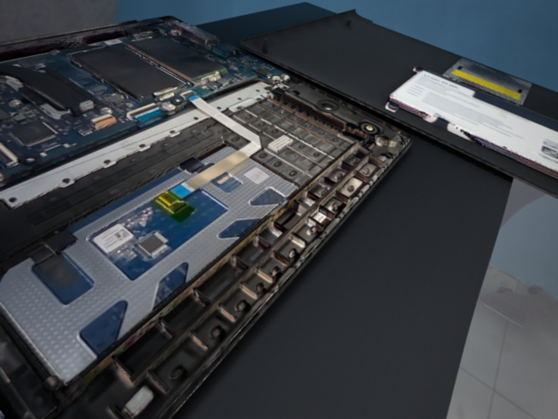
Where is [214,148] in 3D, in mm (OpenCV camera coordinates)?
(-36, -34, 183)

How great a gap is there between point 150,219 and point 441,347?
13.1cm

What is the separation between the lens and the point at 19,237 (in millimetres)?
123

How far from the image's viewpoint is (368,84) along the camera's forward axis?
291 mm

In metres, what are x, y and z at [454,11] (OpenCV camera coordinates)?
(0.474, -0.533, 0.871)

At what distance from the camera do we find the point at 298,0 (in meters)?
1.092

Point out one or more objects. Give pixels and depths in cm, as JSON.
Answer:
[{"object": "white laptop battery", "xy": [489, 118], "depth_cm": 26.4}, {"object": "laptop touchpad ribbon cable", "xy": [253, 147], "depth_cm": 18.4}]

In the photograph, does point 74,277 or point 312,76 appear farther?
point 312,76

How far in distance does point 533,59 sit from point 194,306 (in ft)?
3.531

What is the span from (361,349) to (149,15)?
182.7 centimetres

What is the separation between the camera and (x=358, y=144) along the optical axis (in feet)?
0.638

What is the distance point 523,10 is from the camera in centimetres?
79.3

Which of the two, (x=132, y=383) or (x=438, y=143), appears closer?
(x=132, y=383)

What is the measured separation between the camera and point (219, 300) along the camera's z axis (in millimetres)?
114

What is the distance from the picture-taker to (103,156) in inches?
6.29

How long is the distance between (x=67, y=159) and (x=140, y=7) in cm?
176.0

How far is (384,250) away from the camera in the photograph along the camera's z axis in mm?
159

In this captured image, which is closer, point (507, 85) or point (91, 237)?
point (91, 237)
